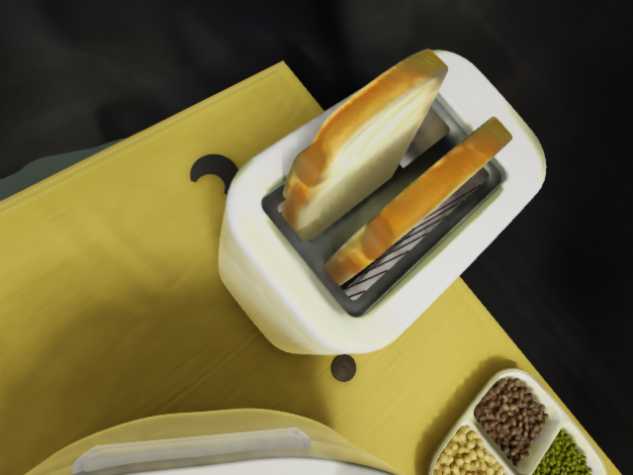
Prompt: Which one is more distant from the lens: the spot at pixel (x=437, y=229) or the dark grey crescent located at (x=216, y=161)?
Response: Between the spot at pixel (x=437, y=229) and the dark grey crescent located at (x=216, y=161), the more distant from the lens is the dark grey crescent located at (x=216, y=161).

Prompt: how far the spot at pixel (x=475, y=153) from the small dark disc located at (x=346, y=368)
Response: The real-world distance between the spot at pixel (x=475, y=153) and the small dark disc located at (x=346, y=368) is approximately 23.6 cm.

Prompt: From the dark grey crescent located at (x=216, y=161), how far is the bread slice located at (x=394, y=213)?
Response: Taking depth into account, the dark grey crescent located at (x=216, y=161) and the bread slice located at (x=394, y=213) are 24.3 cm apart.

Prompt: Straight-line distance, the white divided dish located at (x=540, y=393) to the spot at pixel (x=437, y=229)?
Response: Taking depth into account, the white divided dish located at (x=540, y=393) and the spot at pixel (x=437, y=229) are 26.1 cm apart.

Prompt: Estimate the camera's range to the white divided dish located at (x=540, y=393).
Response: The estimated depth of the white divided dish located at (x=540, y=393) from the camera is 37.5 cm.

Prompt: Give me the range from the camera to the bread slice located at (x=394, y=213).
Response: In camera coordinates, the bread slice located at (x=394, y=213) has a depth of 17.8 cm.

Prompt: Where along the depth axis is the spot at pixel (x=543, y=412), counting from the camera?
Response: In camera coordinates, the spot at pixel (x=543, y=412) has a depth of 38.0 cm.

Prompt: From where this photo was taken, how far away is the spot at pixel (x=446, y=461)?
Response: The distance from the camera to the spot at pixel (x=446, y=461) is 33.4 cm.

